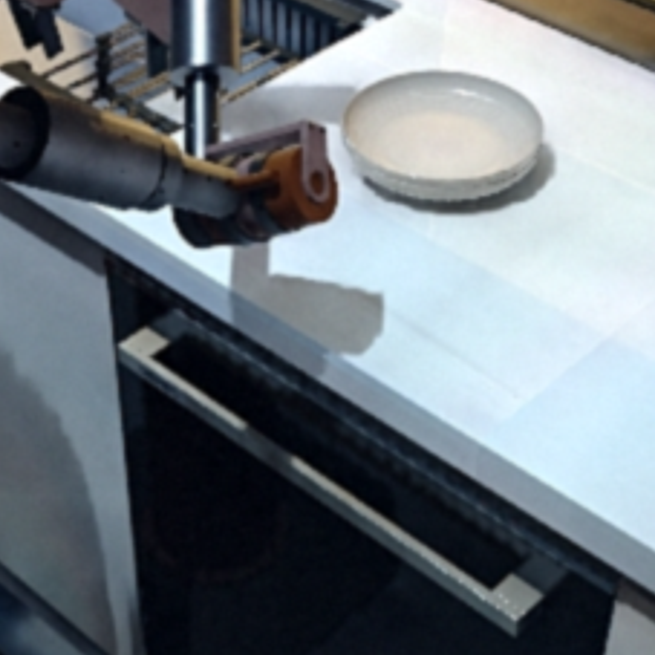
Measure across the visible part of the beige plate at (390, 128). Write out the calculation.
Actual span ≈ 18.9 cm
Opposite edges: (344, 128), (541, 128)
Apparent span = 541 − 344 = 197 px
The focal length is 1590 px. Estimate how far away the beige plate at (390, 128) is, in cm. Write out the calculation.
Distance = focal length × actual span / apparent span = 1590 × 18.9 / 197 = 152.5 cm
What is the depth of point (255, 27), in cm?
193.9
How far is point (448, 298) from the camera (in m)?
1.379
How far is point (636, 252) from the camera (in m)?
1.429
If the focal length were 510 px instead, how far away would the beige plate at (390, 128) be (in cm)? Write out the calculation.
Distance = focal length × actual span / apparent span = 510 × 18.9 / 197 = 48.9 cm
